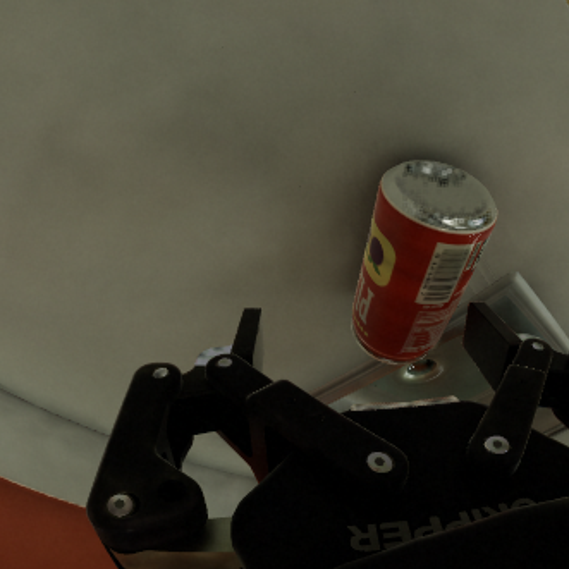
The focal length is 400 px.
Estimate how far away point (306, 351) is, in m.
0.303
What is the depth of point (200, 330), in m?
0.282
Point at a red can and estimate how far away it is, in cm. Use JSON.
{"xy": [401, 263], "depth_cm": 16.9}
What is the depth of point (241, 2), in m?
0.135
